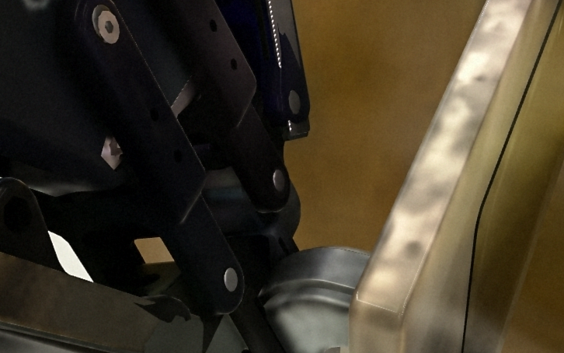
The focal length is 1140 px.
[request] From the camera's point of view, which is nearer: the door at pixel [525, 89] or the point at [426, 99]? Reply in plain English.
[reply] It looks like the door at pixel [525, 89] is nearer.
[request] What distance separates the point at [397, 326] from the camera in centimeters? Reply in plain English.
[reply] I'd say 17.8 centimeters.
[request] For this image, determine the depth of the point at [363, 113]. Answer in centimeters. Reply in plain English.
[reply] Maybe 53.6 centimeters.
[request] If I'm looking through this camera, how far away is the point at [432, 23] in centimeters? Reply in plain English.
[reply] About 50.0 centimeters from the camera.
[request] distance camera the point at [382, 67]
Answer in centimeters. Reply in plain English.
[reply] 51.7 centimeters or so.
